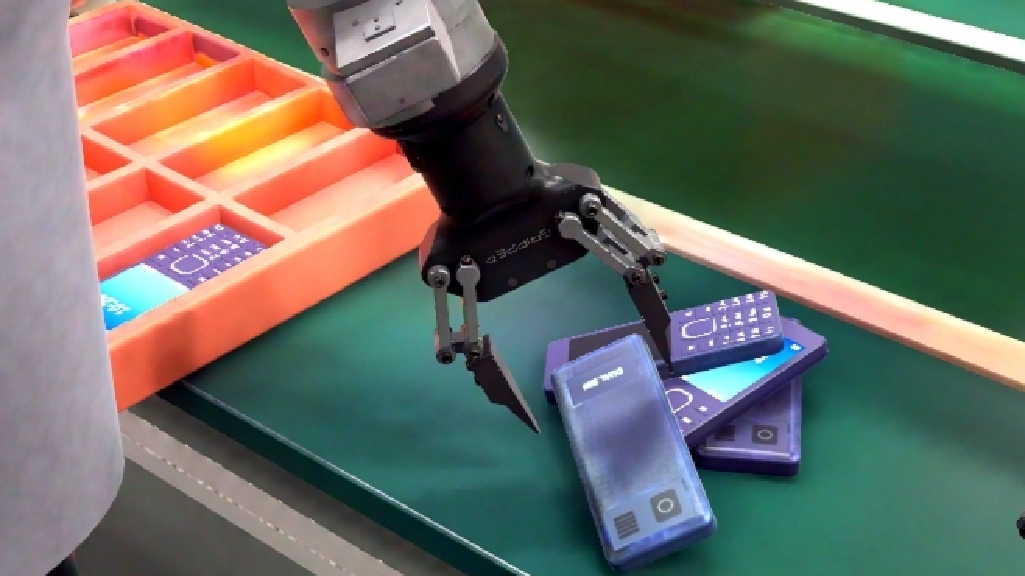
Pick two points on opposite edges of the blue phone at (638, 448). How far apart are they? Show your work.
True size ~ 5.5 cm
Endpoints: (579, 472), (682, 432)
Apparent size = sqrt((682 - 579)**2 + (472 - 432)**2) = 110 px
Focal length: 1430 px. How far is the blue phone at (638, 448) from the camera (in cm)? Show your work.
Distance = focal length * true size / apparent size = 1430 * 5.5 / 110 = 71.5 cm
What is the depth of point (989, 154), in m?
1.044
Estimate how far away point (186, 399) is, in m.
0.806
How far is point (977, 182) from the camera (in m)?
1.009
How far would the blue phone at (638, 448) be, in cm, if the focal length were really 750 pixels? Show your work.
Distance = focal length * true size / apparent size = 750 * 5.5 / 110 = 37.5 cm
